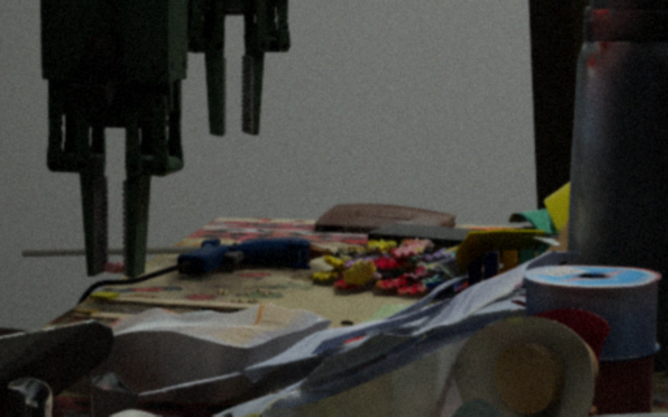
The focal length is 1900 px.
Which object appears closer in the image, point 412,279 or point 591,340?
point 591,340

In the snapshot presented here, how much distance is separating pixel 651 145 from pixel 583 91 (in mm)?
51

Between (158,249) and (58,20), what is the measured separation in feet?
0.96

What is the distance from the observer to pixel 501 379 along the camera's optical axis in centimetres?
93.1

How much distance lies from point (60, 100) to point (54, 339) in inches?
12.80

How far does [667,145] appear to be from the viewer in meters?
1.12

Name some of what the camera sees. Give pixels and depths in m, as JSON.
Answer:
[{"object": "blue glue gun", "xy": [279, 253], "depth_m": 1.499}]

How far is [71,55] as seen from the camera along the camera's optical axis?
1292 mm

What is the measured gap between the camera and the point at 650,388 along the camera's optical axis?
1.01 m

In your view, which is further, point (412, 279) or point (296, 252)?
point (296, 252)

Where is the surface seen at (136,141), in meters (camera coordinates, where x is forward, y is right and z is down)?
(1.292, -0.134, -0.046)

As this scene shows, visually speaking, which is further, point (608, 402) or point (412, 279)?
point (412, 279)

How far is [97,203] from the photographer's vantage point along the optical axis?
1.31m

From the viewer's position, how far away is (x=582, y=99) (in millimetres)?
1126

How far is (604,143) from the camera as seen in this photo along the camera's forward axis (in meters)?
1.11

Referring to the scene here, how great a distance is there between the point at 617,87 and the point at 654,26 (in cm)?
4.1

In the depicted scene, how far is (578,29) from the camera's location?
8.266 ft

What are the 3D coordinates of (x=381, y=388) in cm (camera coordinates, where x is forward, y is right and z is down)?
(90.8, 2.3, 8.6)
